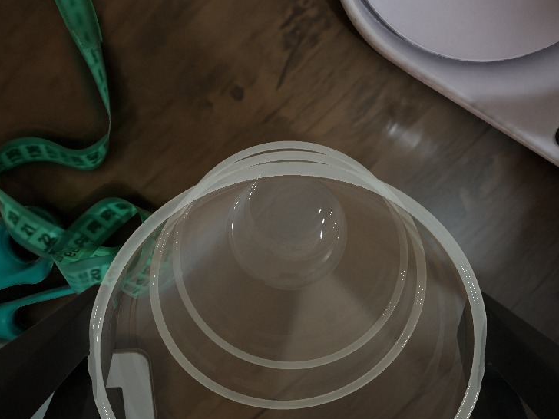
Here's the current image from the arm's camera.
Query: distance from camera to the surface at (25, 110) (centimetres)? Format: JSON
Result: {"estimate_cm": 27.6}
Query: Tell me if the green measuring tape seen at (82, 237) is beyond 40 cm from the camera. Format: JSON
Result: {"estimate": false}
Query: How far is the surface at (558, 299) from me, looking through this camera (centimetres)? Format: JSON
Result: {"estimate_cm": 29.1}
